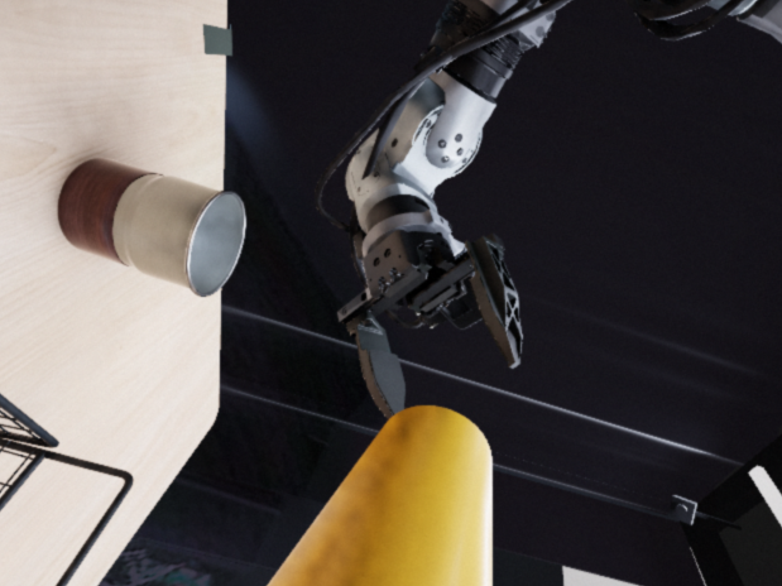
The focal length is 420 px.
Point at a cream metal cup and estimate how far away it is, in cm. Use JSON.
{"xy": [90, 216], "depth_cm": 25.6}
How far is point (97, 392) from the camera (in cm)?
34.9
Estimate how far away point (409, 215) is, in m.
0.266
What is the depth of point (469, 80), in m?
0.263
